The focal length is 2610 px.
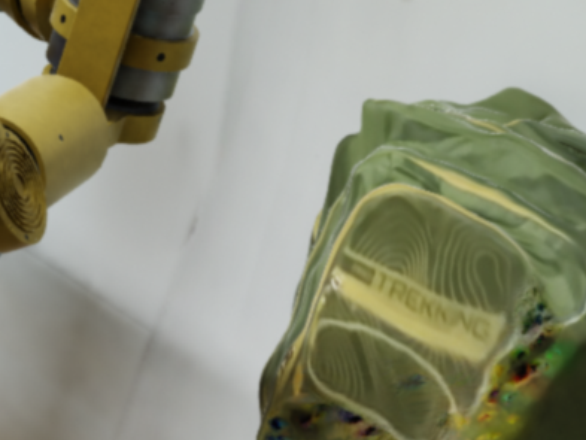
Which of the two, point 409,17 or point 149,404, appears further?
point 149,404

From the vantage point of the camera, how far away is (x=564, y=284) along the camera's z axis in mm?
2034

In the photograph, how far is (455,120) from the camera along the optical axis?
215.6 cm

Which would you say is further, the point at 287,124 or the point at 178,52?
the point at 287,124

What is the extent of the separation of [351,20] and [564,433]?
57.0 cm

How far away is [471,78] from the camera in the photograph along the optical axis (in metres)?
2.391

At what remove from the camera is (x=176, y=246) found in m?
2.647

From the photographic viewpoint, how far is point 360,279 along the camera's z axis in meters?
2.076

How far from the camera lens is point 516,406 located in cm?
203.3

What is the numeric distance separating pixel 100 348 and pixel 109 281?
2.92 inches

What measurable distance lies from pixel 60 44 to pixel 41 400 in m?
0.996

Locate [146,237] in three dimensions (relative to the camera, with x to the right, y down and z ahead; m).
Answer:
(-0.150, 0.018, 2.672)

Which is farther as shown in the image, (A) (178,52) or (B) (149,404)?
(B) (149,404)

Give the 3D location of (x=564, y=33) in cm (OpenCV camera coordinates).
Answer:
(24.1, -16.6, 232.1)

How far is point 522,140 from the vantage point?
2116 millimetres

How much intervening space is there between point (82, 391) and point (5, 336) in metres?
0.124

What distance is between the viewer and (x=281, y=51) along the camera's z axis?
2531mm
